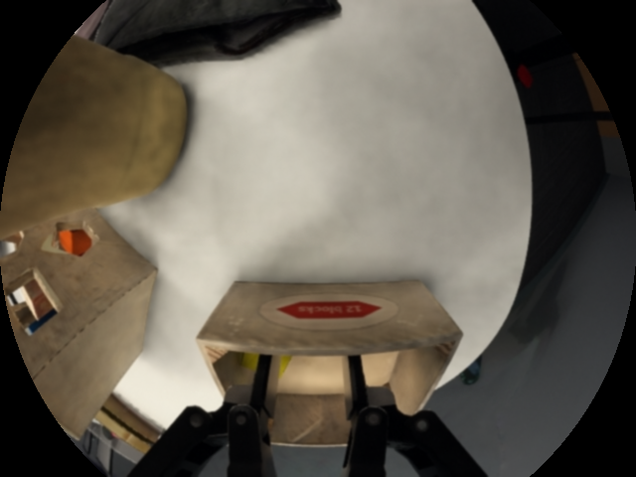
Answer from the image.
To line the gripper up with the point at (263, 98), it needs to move 28mm to the left.
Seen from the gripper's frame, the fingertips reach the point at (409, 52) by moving 63mm to the right, 160mm up and 73mm forward.
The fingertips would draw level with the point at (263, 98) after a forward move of 66mm.
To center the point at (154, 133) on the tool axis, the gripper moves 80mm to the left and 109mm up.
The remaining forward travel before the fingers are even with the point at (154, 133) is 30mm.
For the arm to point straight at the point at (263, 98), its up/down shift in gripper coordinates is 121mm up.
